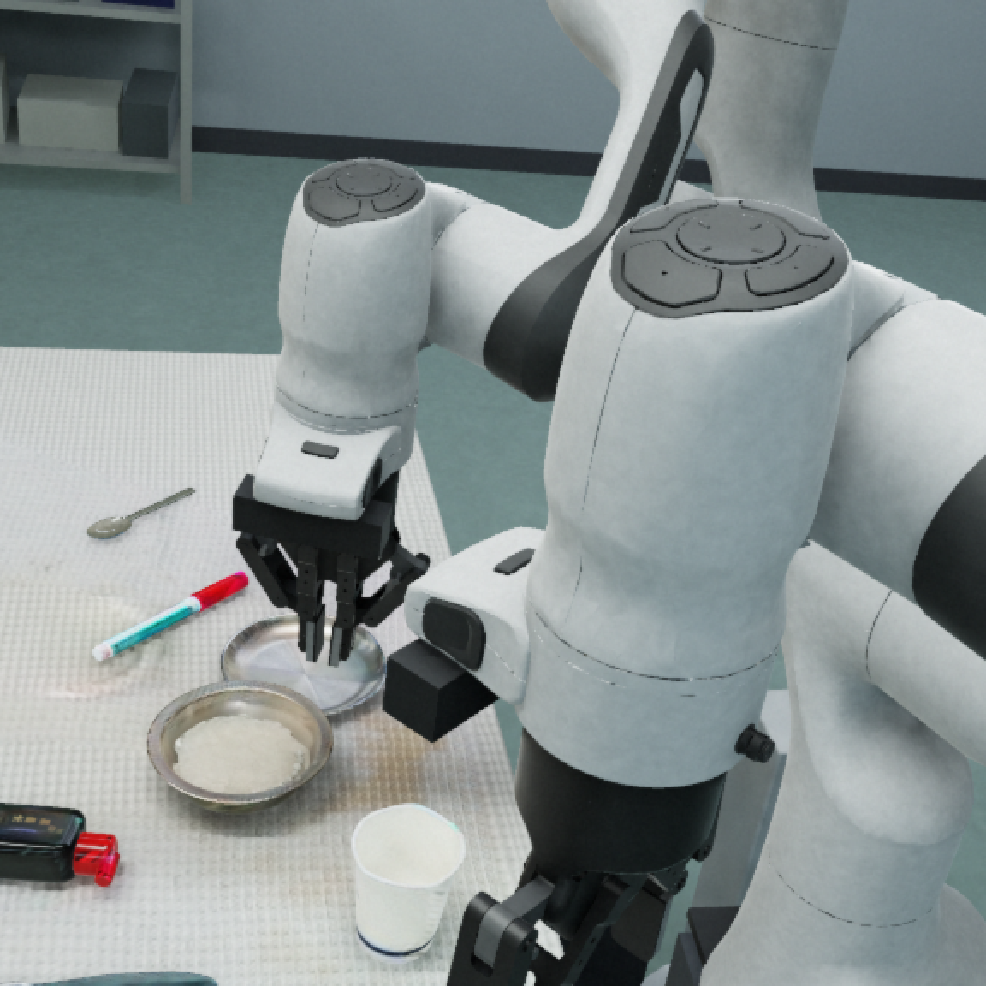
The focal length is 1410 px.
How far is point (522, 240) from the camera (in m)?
0.843
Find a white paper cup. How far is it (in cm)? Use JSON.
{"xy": [397, 849], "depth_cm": 96.5}
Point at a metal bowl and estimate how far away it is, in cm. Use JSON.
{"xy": [312, 724], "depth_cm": 108.3}
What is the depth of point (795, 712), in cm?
82.5
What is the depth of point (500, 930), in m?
0.483
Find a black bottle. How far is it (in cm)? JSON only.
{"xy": [2, 856], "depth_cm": 93.7}
